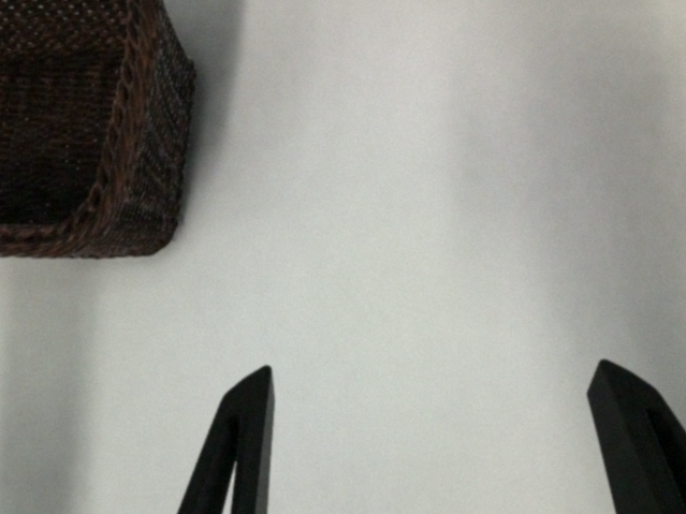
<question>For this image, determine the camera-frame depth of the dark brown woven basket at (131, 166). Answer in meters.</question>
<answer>about 0.328m</answer>
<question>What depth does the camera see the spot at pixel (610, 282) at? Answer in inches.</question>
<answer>about 13.3in</answer>
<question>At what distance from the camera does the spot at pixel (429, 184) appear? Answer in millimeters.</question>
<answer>about 380mm</answer>
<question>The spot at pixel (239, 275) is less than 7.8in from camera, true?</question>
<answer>nope</answer>
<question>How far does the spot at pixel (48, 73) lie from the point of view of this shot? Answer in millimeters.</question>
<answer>about 483mm</answer>
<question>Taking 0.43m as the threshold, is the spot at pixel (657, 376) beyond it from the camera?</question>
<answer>nope</answer>
